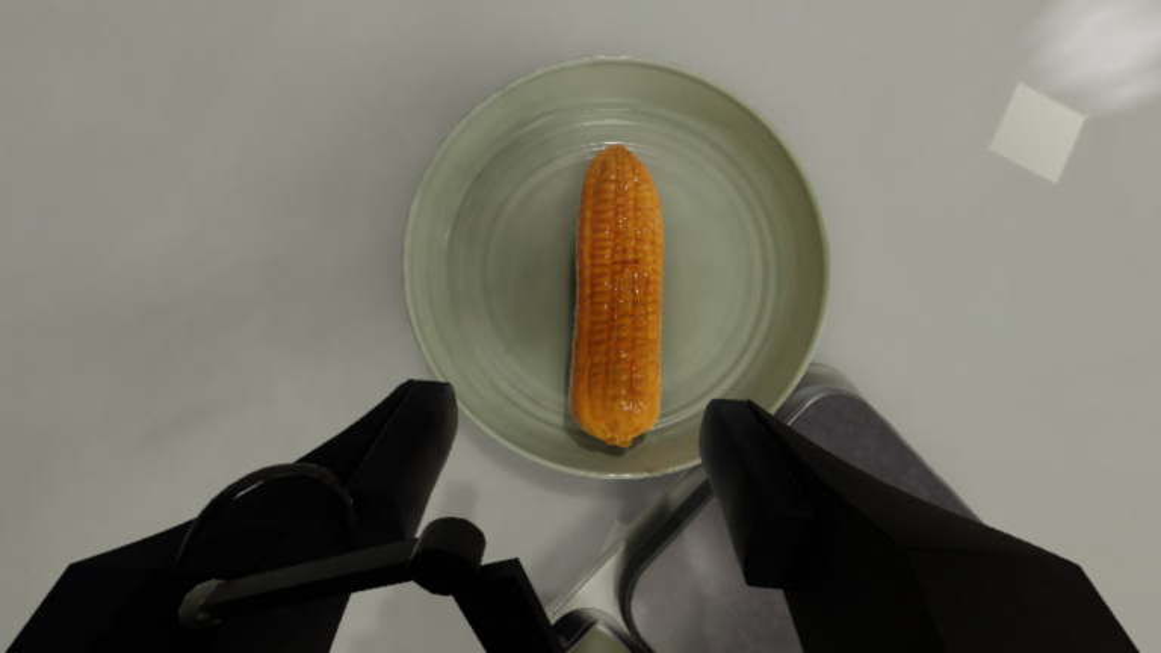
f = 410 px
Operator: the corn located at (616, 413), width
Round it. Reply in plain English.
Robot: The span of the corn located at (616, 413) from edge to edge is 0.04 meters.
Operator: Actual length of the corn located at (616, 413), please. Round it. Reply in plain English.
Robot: The estimated length of the corn located at (616, 413) is 0.13 meters.
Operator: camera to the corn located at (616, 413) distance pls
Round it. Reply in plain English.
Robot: From where the picture was taken, the corn located at (616, 413) is about 0.16 meters away.
